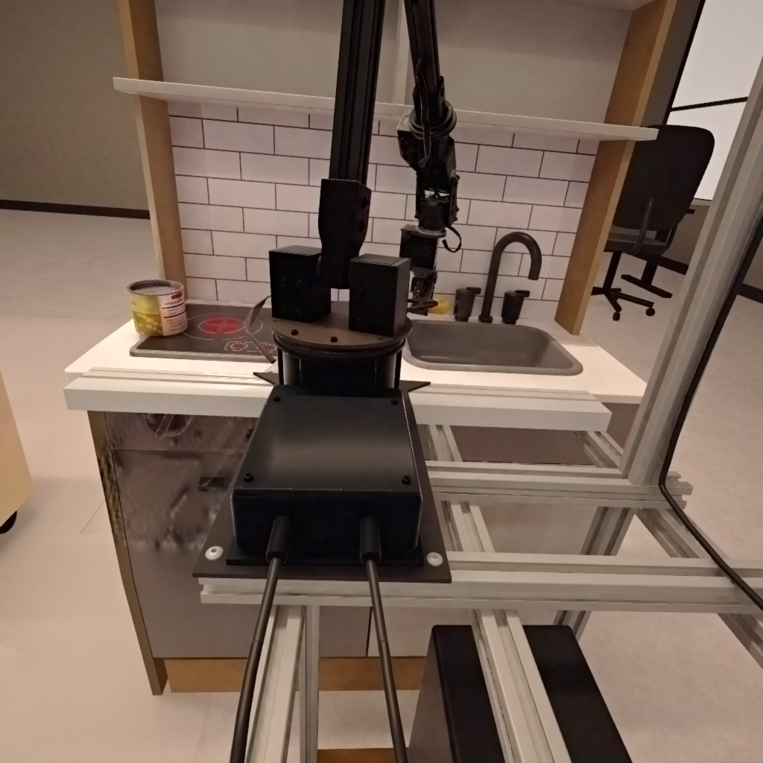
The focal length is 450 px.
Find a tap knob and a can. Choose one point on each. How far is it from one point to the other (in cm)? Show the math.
Tap knob: pixel (513, 308), depth ≈ 71.2 cm
Can: pixel (151, 311), depth ≈ 54.7 cm
Gap across the image ≈ 49.4 cm
Depth gap = 71.2 - 54.7 = 16.5 cm
Total distance = sqrt(gap across the image^2 + depth gap^2) = sqrt(49.4^2 + 16.5^2) = 52.1 cm
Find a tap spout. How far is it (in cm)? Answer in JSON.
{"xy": [494, 273], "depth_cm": 69.7}
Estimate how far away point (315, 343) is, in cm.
27.9
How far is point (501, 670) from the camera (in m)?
0.20
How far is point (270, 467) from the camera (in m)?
0.22
